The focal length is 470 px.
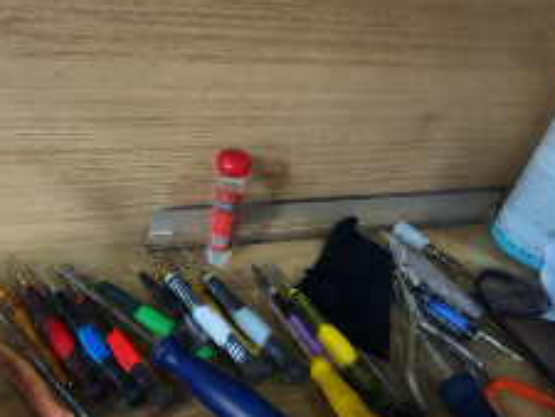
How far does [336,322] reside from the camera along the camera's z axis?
34.3 centimetres

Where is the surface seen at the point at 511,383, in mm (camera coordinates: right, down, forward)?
(130, 106, 331)

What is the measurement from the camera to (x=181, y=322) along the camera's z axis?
30.5 centimetres

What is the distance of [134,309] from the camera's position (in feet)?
0.977

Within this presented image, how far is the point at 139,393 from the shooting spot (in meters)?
0.252

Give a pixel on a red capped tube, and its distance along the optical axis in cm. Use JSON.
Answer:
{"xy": [220, 245], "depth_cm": 34.9}

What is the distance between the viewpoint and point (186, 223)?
1.199ft

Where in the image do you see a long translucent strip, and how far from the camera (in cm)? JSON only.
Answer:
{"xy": [410, 208], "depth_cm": 45.8}

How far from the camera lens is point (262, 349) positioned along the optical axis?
30.8 centimetres

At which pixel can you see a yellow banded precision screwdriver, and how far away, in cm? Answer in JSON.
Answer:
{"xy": [329, 339], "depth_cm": 31.9}

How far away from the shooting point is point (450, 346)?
35.3cm

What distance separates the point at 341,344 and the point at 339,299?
0.044m

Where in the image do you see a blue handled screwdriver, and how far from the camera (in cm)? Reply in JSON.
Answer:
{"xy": [235, 393], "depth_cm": 25.8}

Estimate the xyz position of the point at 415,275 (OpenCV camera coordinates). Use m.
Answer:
(0.093, 0.050, 0.403)

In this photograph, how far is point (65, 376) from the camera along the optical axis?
0.826 feet
